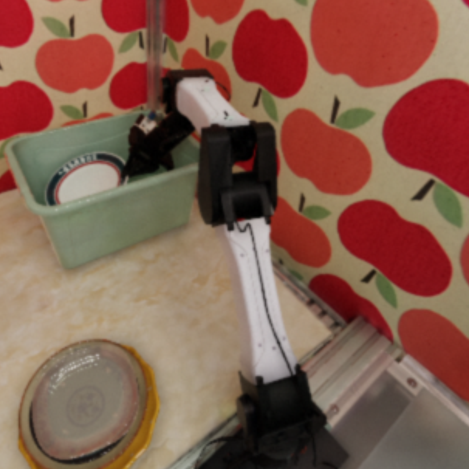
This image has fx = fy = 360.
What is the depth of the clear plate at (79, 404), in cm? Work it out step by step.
Physical size ≈ 14.0 cm
Edge pixels: (67, 349), (100, 447)
Apparent size = sqrt((100 - 67)^2 + (447 - 349)^2) = 103 px
Depth = focal length * physical size / apparent size = 360 * 14.0 / 103 = 48.9 cm
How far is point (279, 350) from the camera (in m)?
0.430
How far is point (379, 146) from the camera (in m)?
0.536
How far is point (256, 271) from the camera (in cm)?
43.9
